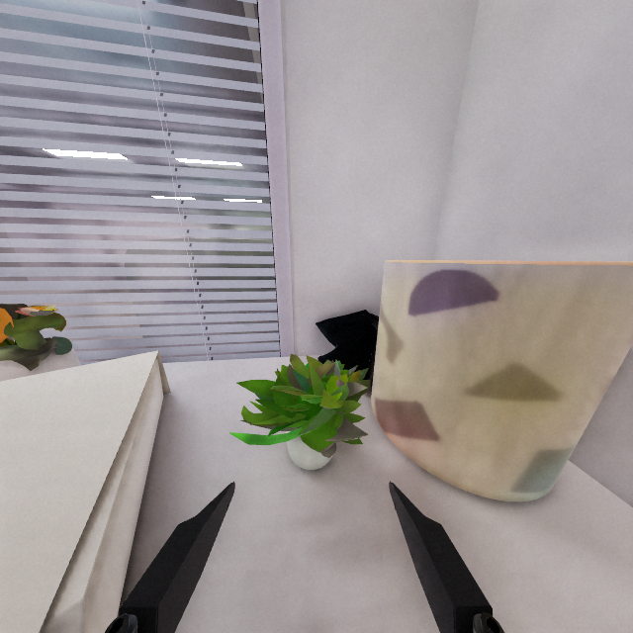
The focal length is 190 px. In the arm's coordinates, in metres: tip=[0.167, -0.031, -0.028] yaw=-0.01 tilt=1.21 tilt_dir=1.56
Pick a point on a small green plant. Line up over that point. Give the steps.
Small green plant: pixel (304, 403)
Where the gripper would land: (312, 515)
Gap right in the image ≈ -0.007 m
Gap up in the image ≈ 0.040 m
Image right, in the arm's axes = (cos(yaw), sin(yaw)) = (cos(-0.01), sin(-0.01)) = (1.000, -0.010)
Image up, in the arm's axes = (-sin(yaw), cos(yaw)) = (0.010, 1.000)
Move = gap right · image right + gap up · image up = -0.007 · (1.000, -0.010) + 0.040 · (0.010, 1.000) = (-0.007, 0.040) m
Goal = tip + move = (0.167, -0.031) + (-0.007, 0.040) = (0.160, 0.009) m
Length of the move = √((-0.007)² + 0.040²) = 0.041 m
Lined up before moving (within 0.02 m)? 0.041 ≥ 0.02, so no
